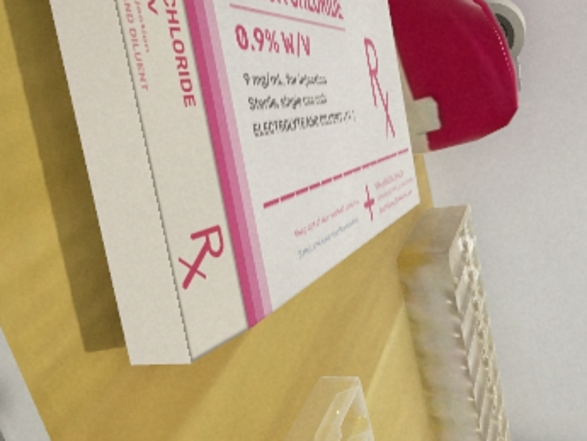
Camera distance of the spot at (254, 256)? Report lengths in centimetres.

19.1

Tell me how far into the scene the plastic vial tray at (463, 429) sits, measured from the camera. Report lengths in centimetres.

43.0

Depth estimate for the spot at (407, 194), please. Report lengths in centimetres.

35.2

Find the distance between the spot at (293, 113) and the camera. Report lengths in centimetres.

23.0

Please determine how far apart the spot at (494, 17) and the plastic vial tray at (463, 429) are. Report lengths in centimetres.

23.1

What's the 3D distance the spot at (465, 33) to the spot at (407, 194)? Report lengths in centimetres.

12.0

